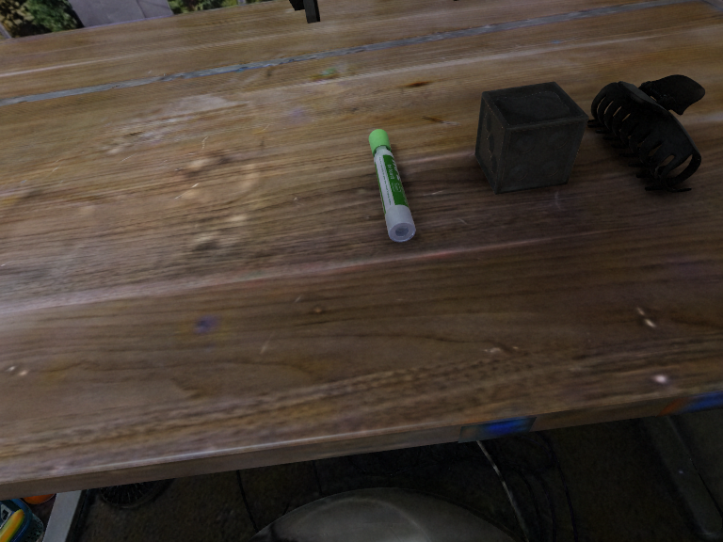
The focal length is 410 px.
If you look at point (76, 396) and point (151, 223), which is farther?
point (151, 223)

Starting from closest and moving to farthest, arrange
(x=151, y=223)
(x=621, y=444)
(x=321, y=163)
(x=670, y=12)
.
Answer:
(x=151, y=223)
(x=321, y=163)
(x=670, y=12)
(x=621, y=444)

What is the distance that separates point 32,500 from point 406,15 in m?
1.29

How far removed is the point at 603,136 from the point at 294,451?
1.043 ft

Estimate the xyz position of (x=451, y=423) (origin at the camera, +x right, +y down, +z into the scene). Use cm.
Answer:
(4.3, 7.3, 19.7)

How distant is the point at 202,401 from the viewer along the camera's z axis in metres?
0.22

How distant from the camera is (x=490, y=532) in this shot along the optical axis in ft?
1.95

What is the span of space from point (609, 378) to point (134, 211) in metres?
0.35

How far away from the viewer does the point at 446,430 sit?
0.20 m

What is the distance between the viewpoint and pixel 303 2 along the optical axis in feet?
0.66

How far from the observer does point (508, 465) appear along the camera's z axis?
0.96 meters

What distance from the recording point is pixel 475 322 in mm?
232

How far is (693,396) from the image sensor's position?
19.5 centimetres

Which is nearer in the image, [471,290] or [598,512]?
[471,290]

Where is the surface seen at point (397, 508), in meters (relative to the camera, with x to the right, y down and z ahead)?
(0.054, 0.356, 0.621)

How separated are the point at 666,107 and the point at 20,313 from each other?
0.45m

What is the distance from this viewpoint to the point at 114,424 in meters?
0.21
